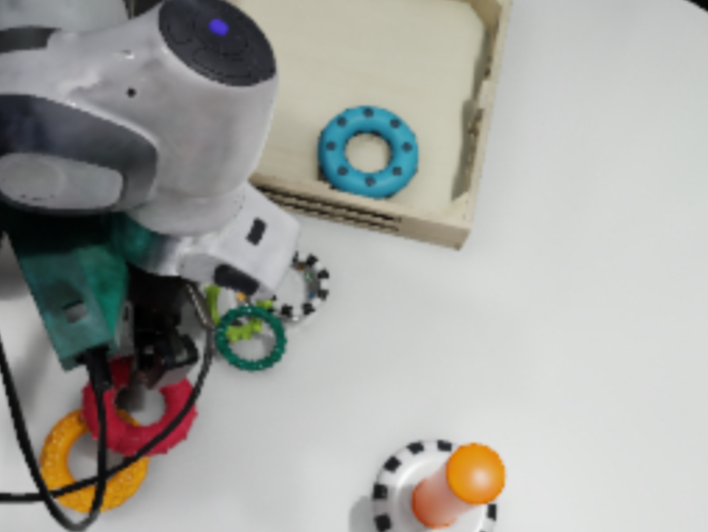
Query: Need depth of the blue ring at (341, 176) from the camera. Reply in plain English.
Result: The distance between the lens and the blue ring at (341, 176) is 89.3 centimetres.
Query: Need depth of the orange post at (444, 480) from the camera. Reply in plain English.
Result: The distance between the lens and the orange post at (444, 480) is 65.6 centimetres.
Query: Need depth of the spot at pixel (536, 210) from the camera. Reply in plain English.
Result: The distance between the lens and the spot at pixel (536, 210) is 93.1 centimetres.
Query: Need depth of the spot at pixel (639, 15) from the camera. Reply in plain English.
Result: The distance between the lens and the spot at pixel (639, 15) is 101.8 centimetres.
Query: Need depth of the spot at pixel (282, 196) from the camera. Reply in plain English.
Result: The distance between the lens and the spot at pixel (282, 196) is 87.7 centimetres.
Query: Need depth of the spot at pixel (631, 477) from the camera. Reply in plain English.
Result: The distance between the lens and the spot at pixel (631, 477) is 85.2 centimetres.
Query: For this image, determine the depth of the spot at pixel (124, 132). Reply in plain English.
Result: The z-distance from the camera to the spot at pixel (124, 132) is 52.6 centimetres.
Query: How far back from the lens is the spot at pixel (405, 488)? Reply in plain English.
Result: The range from the camera to the spot at pixel (405, 488) is 80.6 centimetres.
